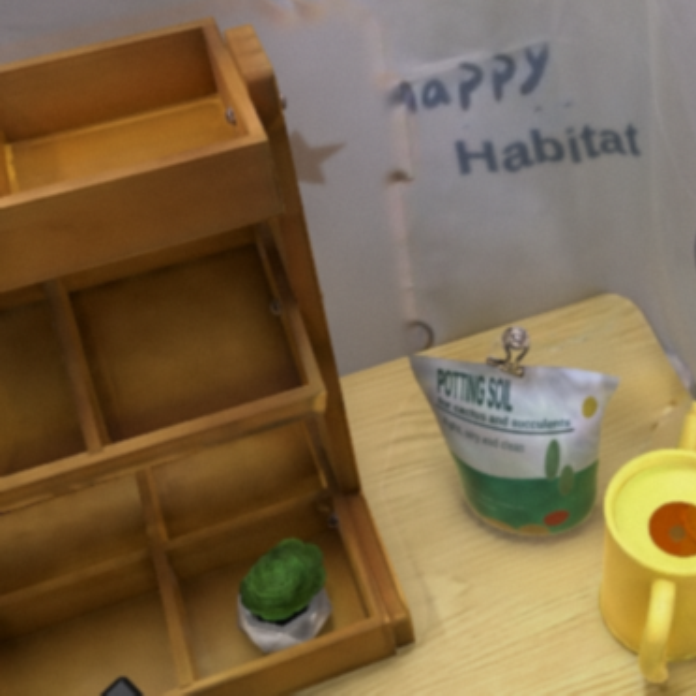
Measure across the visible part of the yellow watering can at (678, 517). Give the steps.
Real span ≈ 17.4 cm
Edges: (669, 662), (685, 412)
Span in pixels = sqrt((685 - 669)^2 + (662 - 412)^2) = 251 px
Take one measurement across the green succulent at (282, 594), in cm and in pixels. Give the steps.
Real span ≈ 5.9 cm
Edges: (237, 602), (323, 588)
Span in pixels = sqrt((323 - 237)^2 + (602 - 588)^2) = 87 px
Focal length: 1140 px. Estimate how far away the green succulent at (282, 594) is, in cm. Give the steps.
Depth = focal length * real span / span in pixels = 1140 * 5.9 / 87 = 77.3 cm
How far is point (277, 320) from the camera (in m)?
0.741
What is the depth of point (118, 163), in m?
0.627
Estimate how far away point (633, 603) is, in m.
0.752
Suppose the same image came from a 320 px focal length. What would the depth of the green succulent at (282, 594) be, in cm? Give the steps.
Depth = focal length * real span / span in pixels = 320 * 5.9 / 87 = 21.7 cm
